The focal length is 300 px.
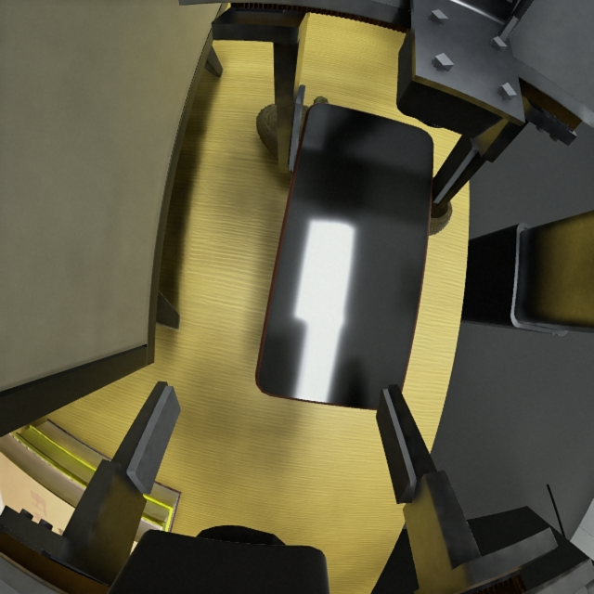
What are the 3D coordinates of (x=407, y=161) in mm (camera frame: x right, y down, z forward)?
(58, -72, 140)

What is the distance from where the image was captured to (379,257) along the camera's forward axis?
5.46 inches

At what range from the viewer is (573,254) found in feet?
0.829

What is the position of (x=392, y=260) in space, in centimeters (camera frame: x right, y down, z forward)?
(4.6, -1.8, 13.9)

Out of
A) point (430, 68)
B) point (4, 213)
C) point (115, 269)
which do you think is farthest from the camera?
point (115, 269)

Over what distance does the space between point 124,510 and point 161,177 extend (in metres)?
0.210

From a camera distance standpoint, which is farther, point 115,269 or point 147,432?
point 115,269

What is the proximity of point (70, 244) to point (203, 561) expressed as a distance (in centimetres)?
13.8

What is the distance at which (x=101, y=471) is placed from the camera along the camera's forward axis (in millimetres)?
63

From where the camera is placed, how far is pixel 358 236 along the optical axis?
138 mm

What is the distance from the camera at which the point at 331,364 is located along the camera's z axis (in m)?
0.137

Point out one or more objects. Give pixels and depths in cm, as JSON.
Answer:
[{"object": "dark phone", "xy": [369, 321], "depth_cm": 13.8}, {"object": "dark purple book", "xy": [86, 451], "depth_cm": 31.9}, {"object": "bright yellow book", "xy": [67, 463], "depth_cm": 27.5}]

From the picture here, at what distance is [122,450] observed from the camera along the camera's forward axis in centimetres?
7.6

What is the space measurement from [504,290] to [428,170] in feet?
1.138

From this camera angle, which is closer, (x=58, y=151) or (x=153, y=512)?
(x=58, y=151)

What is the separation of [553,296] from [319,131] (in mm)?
356

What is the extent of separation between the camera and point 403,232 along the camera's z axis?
0.457ft

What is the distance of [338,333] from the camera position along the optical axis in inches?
5.42
